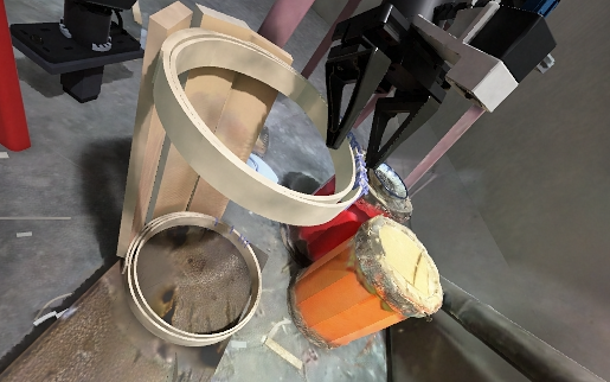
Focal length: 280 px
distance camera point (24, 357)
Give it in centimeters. 22.1cm
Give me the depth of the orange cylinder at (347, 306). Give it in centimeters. 45.0cm
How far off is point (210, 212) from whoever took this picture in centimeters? 41.8cm
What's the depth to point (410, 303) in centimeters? 39.7cm
